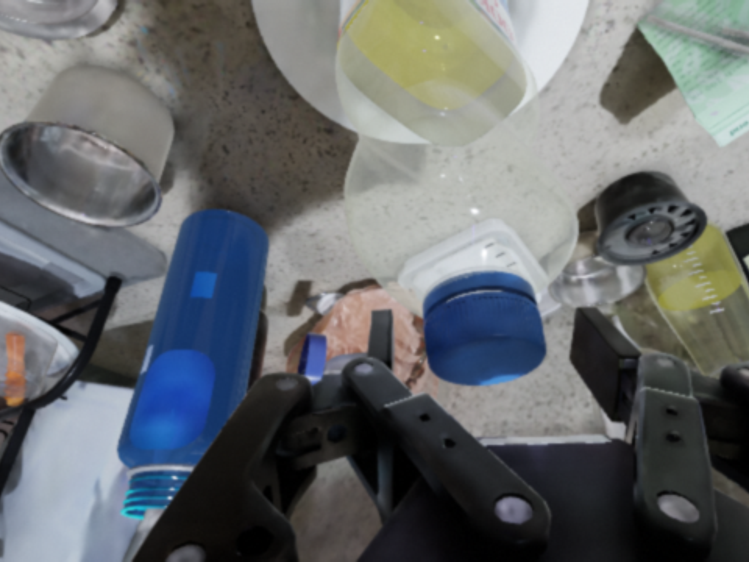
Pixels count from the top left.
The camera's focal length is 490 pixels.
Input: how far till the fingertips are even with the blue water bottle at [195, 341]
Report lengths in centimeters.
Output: 22.0 centimeters
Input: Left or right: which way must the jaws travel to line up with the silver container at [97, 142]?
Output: left
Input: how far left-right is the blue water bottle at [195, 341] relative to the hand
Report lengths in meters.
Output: 0.198 meters to the left
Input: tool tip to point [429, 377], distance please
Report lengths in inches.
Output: 16.6 inches
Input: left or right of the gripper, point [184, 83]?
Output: left
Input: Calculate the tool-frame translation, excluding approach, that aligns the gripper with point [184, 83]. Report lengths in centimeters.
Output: 19.1 centimeters to the left, then 9.0 centimeters up
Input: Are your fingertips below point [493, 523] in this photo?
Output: no
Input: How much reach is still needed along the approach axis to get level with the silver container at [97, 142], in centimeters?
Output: 29.7 centimeters
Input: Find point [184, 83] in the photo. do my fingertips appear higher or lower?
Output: lower
